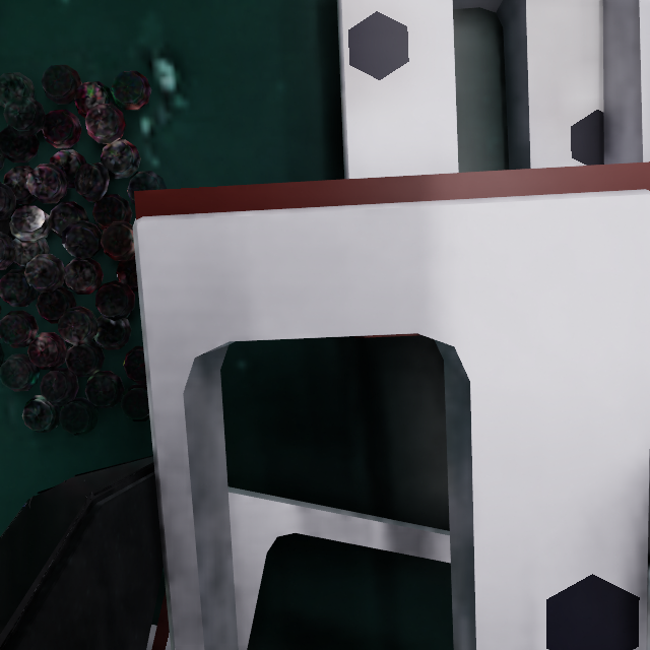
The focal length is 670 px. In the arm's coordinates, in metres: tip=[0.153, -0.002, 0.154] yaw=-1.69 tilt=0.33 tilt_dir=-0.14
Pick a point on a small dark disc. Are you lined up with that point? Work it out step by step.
Small dark disc: at (137, 89)
Where the gripper would land: (378, 389)
Error right in the image ≈ -0.059 m
Error up in the image ≈ 0.082 m
Image right, in the arm's axes = (cos(yaw), sin(yaw)) = (cos(-1.69), sin(-1.69)) = (-0.119, -0.993)
Image up, in the arm's axes = (-sin(yaw), cos(yaw)) = (0.993, -0.119)
Move = error right × image right + error up × image up = -0.059 × (-0.119, -0.993) + 0.082 × (0.993, -0.119) = (0.088, 0.049) m
Target = tip + move = (0.153, -0.002) + (0.088, 0.049) = (0.241, 0.047) m
Length of the move = √(0.088² + 0.049²) = 0.101 m
Lined up (within 0.02 m)? 0.101 ≥ 0.02, so no
